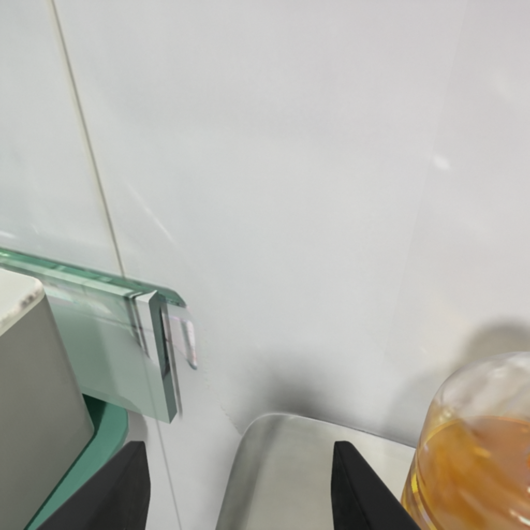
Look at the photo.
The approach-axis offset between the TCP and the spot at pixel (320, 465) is 11.5 centimetres.
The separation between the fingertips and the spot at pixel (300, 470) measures 17.1 centimetres.
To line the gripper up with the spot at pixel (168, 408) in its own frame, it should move 6.1 centimetres to the left and 14.5 centimetres down.
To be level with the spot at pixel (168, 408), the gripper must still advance 18.0 centimetres.
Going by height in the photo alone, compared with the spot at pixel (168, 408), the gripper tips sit lower.
